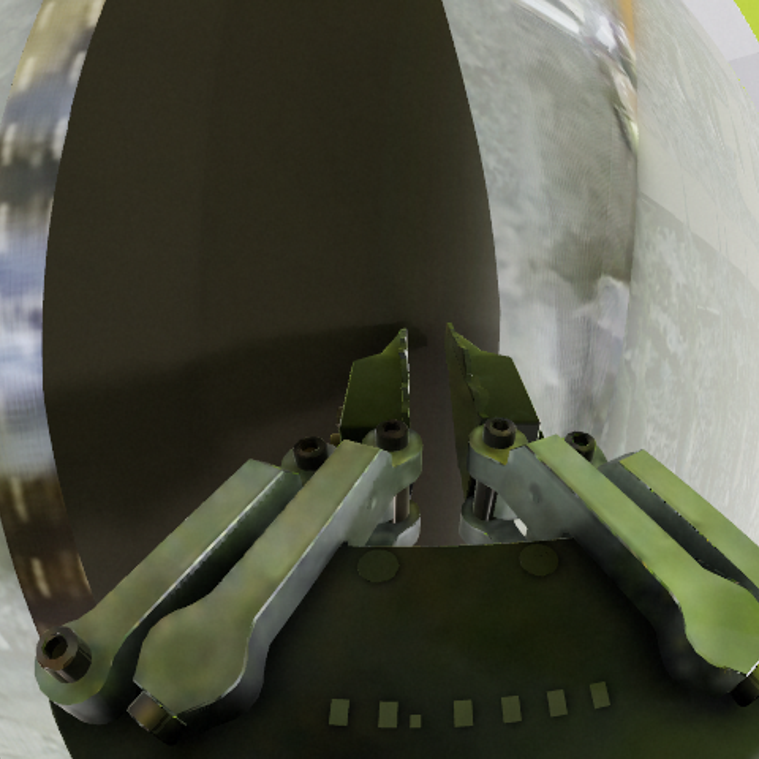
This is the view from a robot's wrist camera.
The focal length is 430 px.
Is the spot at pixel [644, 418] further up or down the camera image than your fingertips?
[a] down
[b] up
a

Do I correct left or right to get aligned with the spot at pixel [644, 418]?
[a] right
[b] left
a

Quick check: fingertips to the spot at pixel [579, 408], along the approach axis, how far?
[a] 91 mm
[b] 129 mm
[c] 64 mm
c

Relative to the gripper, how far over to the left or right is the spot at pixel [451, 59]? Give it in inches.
0.4 in right.

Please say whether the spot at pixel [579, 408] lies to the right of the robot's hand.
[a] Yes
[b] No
a

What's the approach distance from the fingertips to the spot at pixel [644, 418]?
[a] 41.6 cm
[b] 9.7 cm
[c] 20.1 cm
b

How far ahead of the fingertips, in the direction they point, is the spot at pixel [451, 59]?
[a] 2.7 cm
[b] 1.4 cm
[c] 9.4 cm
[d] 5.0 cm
d

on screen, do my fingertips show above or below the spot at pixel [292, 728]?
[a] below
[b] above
b

